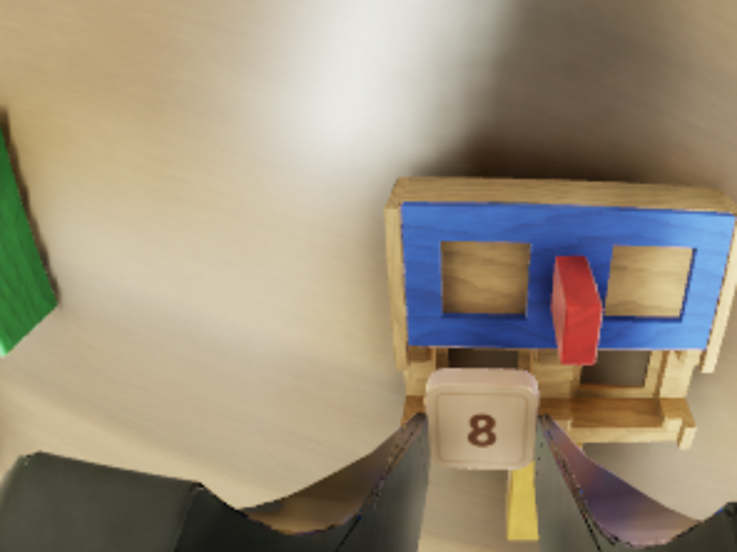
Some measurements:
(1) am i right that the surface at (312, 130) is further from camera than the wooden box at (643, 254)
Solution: yes
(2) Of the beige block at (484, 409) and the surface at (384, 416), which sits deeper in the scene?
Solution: the surface at (384, 416)
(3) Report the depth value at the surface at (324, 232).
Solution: 6.6 inches
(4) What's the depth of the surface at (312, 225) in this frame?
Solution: 6.6 inches
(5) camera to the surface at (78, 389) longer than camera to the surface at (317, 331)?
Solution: yes
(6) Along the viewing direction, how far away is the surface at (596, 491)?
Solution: 3.2 inches
